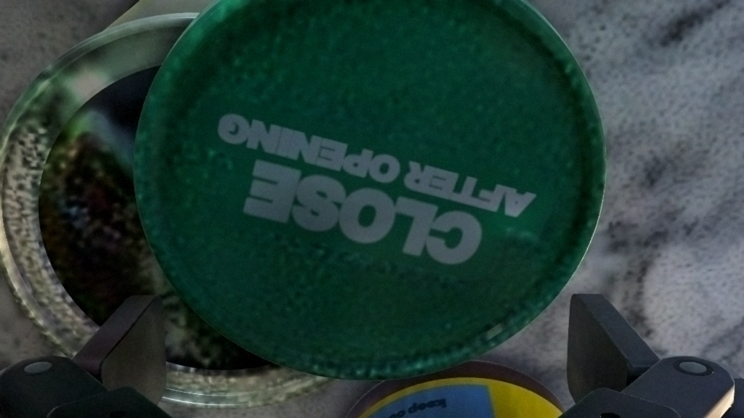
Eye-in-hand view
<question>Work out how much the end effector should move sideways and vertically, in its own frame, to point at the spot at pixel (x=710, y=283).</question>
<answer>right by 10.2 cm and down by 1.0 cm</answer>
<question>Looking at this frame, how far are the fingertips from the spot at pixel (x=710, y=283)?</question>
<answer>around 11.6 cm</answer>
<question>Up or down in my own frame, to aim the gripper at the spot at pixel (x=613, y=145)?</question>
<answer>up</answer>
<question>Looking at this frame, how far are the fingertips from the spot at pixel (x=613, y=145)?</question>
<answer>around 8.6 cm</answer>
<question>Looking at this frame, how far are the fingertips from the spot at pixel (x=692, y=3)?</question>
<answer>around 11.2 cm</answer>
